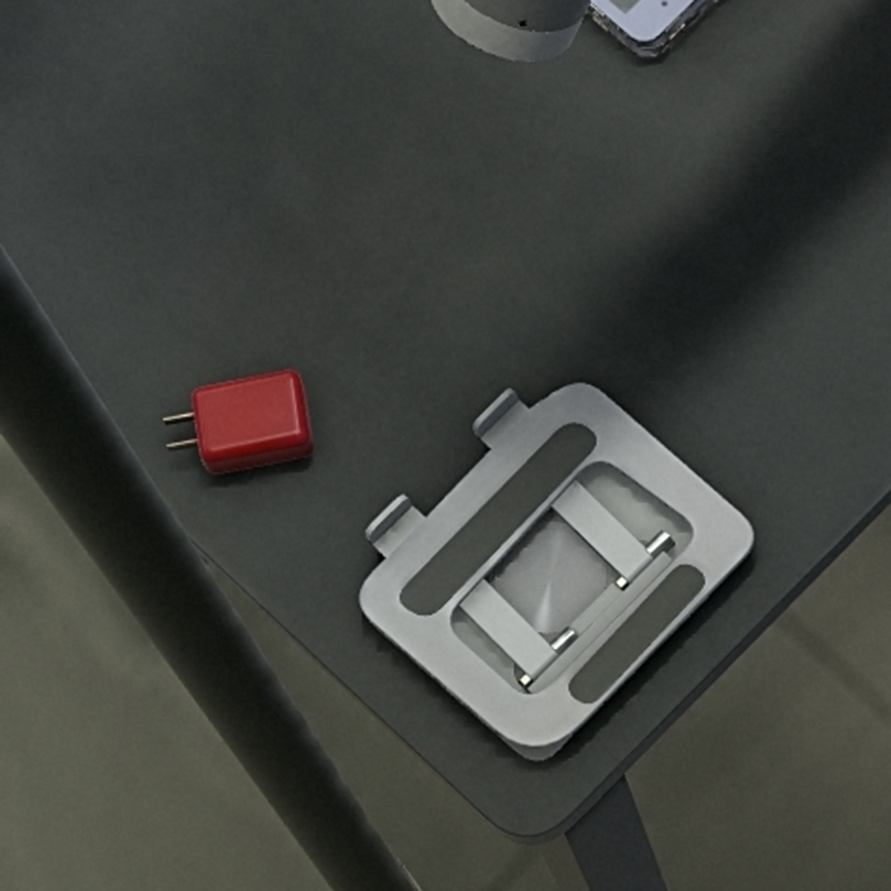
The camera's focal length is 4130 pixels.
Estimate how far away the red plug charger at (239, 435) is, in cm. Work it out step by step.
Actual size ≈ 4.0 cm
Opposite edges: (229, 380), (246, 468)
Apparent size = √((246 - 229)² + (468 - 380)²) = 90 px
Distance from the camera = focal length × actual size / apparent size = 4130 × 4.0 / 90 = 183.6 cm
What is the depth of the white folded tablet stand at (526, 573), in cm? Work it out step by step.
Actual size ≈ 14.3 cm
Opposite edges: (428, 675), (656, 441)
Apparent size = √((656 - 428)² + (675 - 441)²) = 327 px
Distance from the camera = focal length × actual size / apparent size = 4130 × 14.3 / 327 = 180.6 cm
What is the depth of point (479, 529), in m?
1.80
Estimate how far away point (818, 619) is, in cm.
256.7
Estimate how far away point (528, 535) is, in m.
1.81
